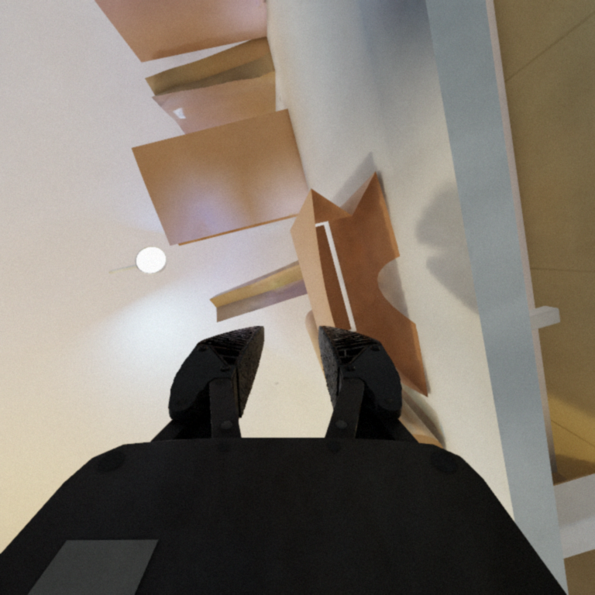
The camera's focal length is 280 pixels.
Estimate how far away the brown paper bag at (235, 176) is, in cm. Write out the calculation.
Real size ≈ 33.1 cm
Edge pixels: (150, 198), (300, 160)
Apparent size = √((300 - 150)² + (198 - 160)²) = 155 px
Distance = focal length × real size / apparent size = 280 × 33.1 / 155 = 59.8 cm
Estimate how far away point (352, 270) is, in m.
0.423
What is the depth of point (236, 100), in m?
0.679
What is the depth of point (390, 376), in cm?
11.2
